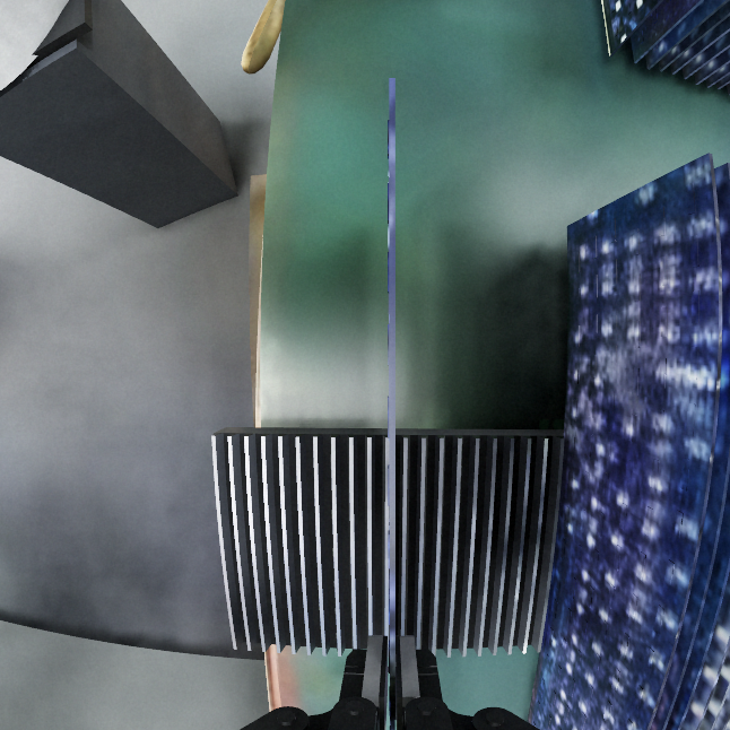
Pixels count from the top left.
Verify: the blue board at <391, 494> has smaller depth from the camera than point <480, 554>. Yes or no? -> yes
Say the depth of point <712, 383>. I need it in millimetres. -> around 132 millimetres
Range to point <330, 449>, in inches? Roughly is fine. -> around 10 inches
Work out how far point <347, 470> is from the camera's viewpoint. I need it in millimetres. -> around 261 millimetres
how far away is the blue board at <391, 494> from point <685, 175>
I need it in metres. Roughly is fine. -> around 0.15 metres
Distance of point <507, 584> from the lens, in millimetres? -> around 258 millimetres
